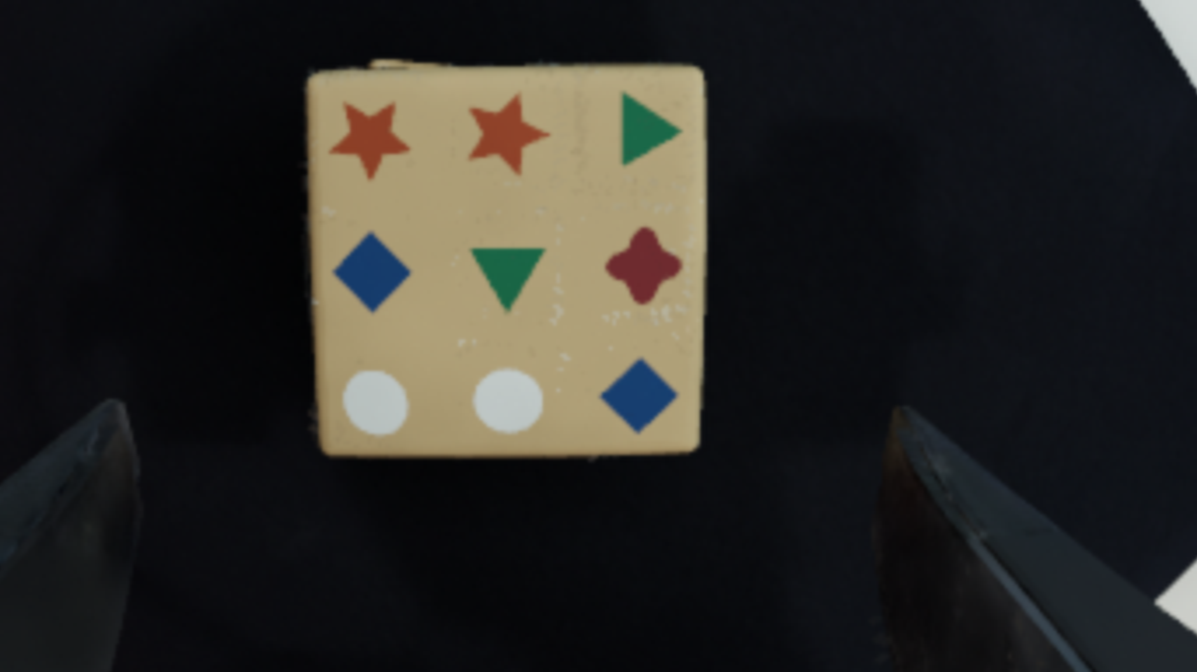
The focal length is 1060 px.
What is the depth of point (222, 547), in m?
0.21
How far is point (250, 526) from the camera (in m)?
0.21
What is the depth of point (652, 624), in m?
0.22
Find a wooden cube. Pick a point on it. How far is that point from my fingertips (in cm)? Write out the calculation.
Where the fingertips would meet: pixel (499, 467), depth: about 10.9 cm
Wooden cube: pixel (540, 211), depth: about 15.0 cm
Ahead = object depth - fingertip depth = 15.0 - 10.9 = 4.1 cm
Right of the fingertips: about 0.5 cm
Down from the fingertips: about -2.7 cm
Total distance = sqrt(ahead^2 + right^2 + down^2) = sqrt(4.1^2 + 0.5^2 + (-2.7)^2) = 4.9 cm
